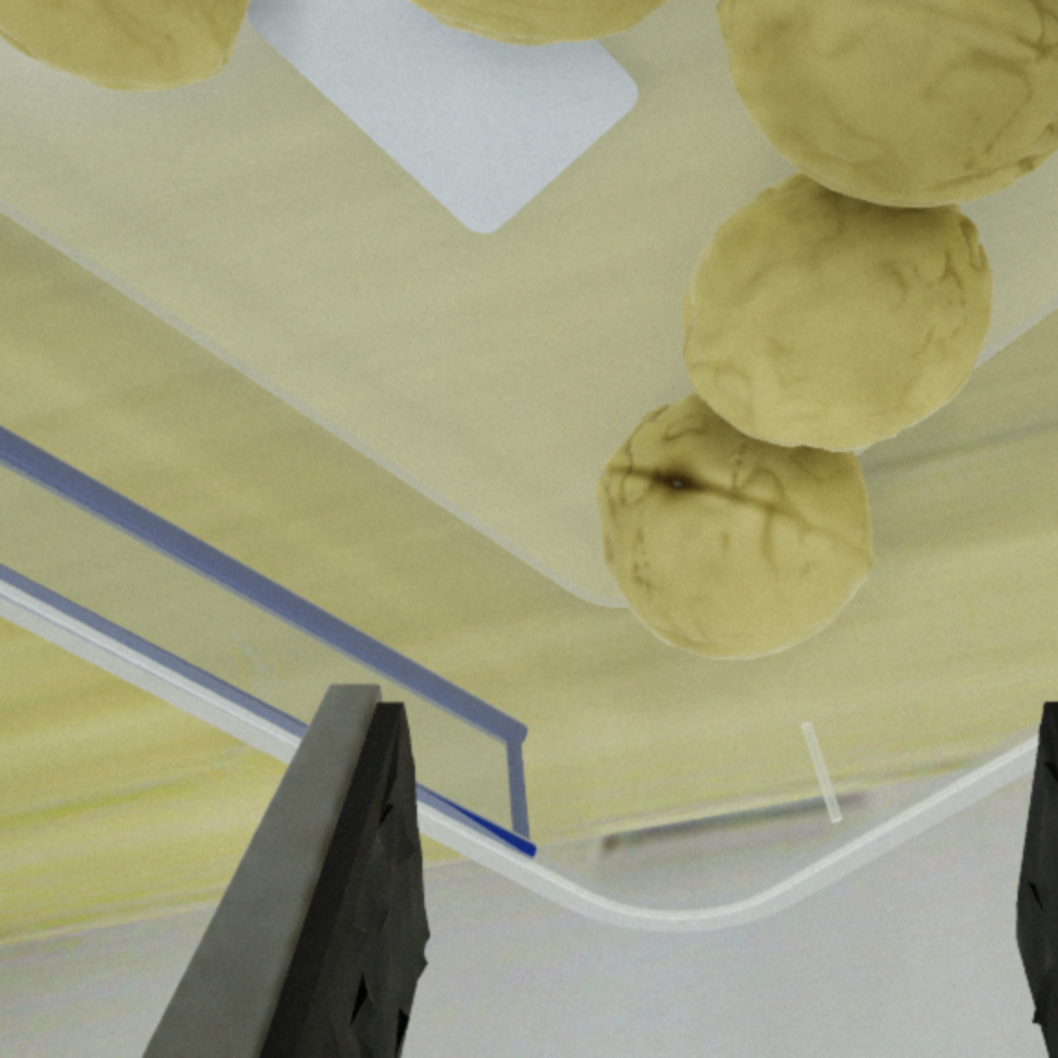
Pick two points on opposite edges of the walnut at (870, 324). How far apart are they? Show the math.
True span ≈ 3.7 cm
Edges: (687, 286), (981, 348)
Span in the image = √((981 - 687)² + (348 - 286)²) = 300 px
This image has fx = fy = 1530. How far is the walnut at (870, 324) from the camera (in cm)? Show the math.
Depth = focal length · true span / span in the image = 1530 · 3.7 / 300 = 18.9 cm
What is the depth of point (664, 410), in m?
0.212
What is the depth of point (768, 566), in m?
0.198
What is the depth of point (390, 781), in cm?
11.1
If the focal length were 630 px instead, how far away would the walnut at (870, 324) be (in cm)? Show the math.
Depth = focal length · true span / span in the image = 630 · 3.7 / 300 = 7.8 cm
